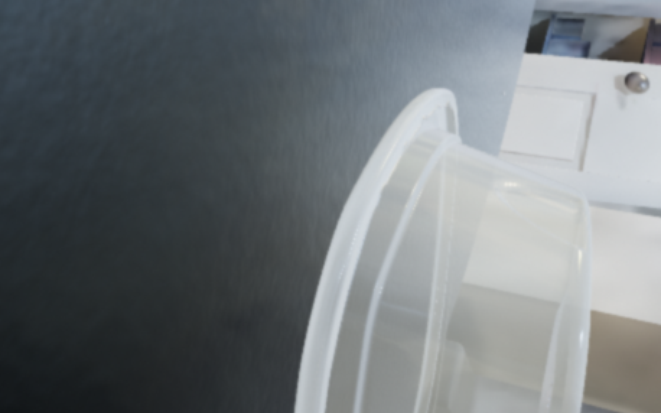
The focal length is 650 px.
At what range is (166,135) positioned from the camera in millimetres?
90

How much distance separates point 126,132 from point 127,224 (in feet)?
0.040

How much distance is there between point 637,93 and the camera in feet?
5.917

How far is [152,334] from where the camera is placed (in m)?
0.095

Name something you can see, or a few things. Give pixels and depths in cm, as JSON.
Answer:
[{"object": "clear lunchbox", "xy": [462, 243], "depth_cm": 15.7}]

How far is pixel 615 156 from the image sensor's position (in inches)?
70.05

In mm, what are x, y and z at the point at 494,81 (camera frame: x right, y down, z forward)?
(97, -74, 385)

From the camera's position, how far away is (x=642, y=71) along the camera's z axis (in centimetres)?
184.6

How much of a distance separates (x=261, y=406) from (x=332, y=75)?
7.3 cm

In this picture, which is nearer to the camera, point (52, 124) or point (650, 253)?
point (52, 124)

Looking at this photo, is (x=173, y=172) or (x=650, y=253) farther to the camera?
(x=650, y=253)

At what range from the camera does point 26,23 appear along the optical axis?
65mm

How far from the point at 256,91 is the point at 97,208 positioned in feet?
0.135

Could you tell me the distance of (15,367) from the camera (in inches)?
2.80

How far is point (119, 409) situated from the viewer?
9.0 centimetres

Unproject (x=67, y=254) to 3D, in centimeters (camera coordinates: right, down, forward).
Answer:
(-3.0, 0.6, 7.6)

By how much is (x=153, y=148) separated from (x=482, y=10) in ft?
0.835

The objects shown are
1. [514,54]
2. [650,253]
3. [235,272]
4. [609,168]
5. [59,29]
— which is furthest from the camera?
[609,168]
